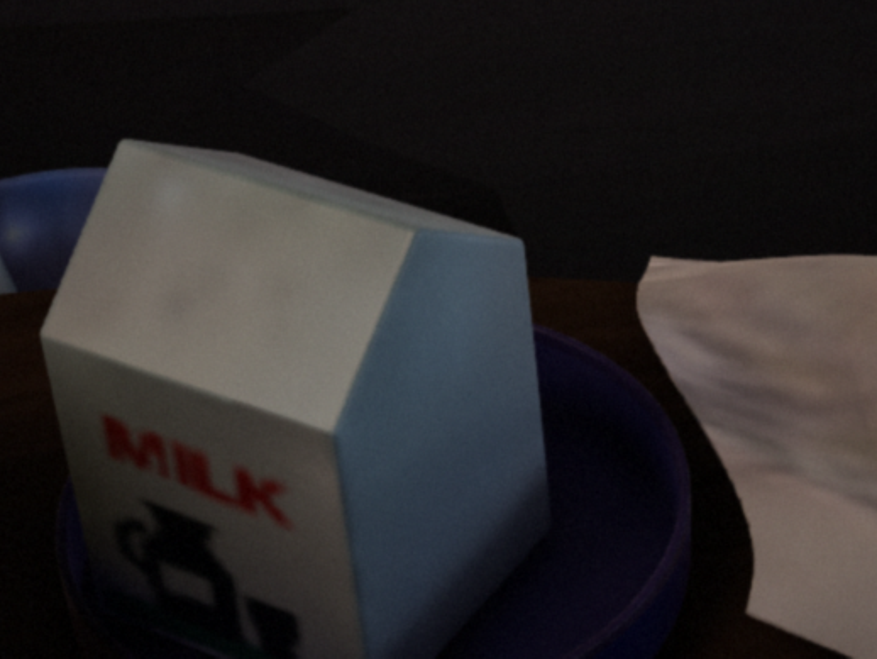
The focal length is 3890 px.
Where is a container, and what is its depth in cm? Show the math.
Position in the image: (310, 326)
Edge pixels: (54, 398), (539, 398)
Size in pixels = 539 − 54 = 485 px
Actual size ≈ 7.0 cm
Depth = focal length × actual size / size in pixels = 3890 × 7.0 / 485 = 56.1 cm
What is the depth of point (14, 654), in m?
0.575
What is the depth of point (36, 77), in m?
1.517
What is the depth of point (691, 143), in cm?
153.9
